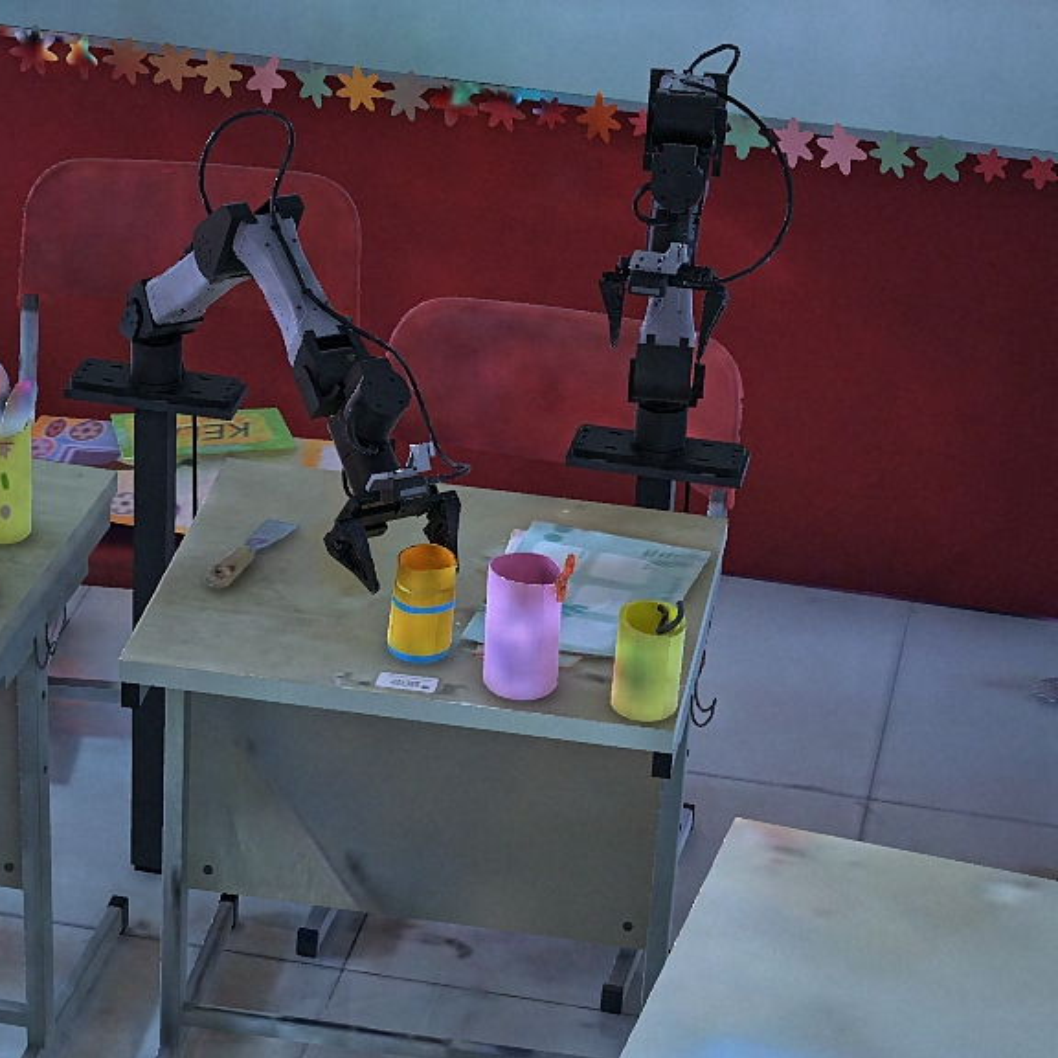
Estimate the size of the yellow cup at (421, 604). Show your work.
Actual size ≈ 12.7 cm
Edge pixels: (417, 663), (427, 544)
Apparent size = √((427 - 417)² + (663 - 544)²) = 119 px
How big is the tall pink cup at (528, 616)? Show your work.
Actual size ≈ 15.4 cm
Edge pixels: (525, 699), (532, 553)
Apparent size = √((532 - 525)² + (699 - 553)²) = 146 px
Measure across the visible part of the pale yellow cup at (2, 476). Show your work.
Actual size ≈ 19.8 cm
Edge pixels: (0, 543), (7, 374)
Apparent size = √((7 - 0)² + (543 - 374)²) = 169 px
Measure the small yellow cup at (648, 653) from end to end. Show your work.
Actual size ≈ 12.7 cm
Edge pixels: (642, 721), (654, 600)
Apparent size = √((654 - 642)² + (721 - 600)²) = 122 px
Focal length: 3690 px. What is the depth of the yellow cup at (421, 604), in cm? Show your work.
Distance from the camera = focal length × actual size / apparent size = 3690 × 12.7 / 119 = 393.8 cm
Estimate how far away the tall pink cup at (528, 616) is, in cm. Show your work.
Distance from the camera = focal length × actual size / apparent size = 3690 × 15.4 / 146 = 389.2 cm
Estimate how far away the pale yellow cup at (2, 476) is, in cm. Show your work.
Distance from the camera = focal length × actual size / apparent size = 3690 × 19.8 / 169 = 432.3 cm
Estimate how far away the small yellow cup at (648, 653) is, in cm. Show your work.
Distance from the camera = focal length × actual size / apparent size = 3690 × 12.7 / 122 = 384.1 cm
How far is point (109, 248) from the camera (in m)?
5.050
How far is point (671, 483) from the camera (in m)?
4.380
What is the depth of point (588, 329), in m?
4.655
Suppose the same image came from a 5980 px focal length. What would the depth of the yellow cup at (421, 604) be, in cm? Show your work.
Distance from the camera = focal length × actual size / apparent size = 5980 × 12.7 / 119 = 638.2 cm
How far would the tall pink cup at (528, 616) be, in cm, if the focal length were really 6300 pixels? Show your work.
Distance from the camera = focal length × actual size / apparent size = 6300 × 15.4 / 146 = 664.5 cm
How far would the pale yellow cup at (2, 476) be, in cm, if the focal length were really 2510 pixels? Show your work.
Distance from the camera = focal length × actual size / apparent size = 2510 × 19.8 / 169 = 294.1 cm
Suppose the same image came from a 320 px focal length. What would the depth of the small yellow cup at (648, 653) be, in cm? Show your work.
Distance from the camera = focal length × actual size / apparent size = 320 × 12.7 / 122 = 33.3 cm
